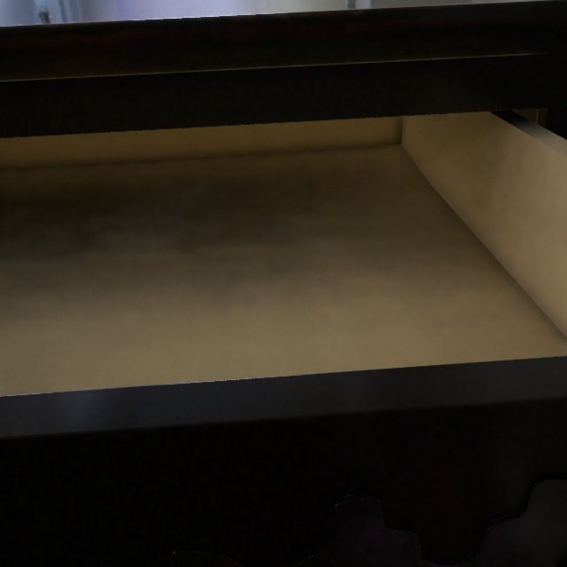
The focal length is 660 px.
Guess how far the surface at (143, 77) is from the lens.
Somewhere near 27.0 cm.
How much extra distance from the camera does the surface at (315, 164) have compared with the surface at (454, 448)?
Just about 38.1 cm.
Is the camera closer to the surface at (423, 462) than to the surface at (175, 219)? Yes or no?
yes
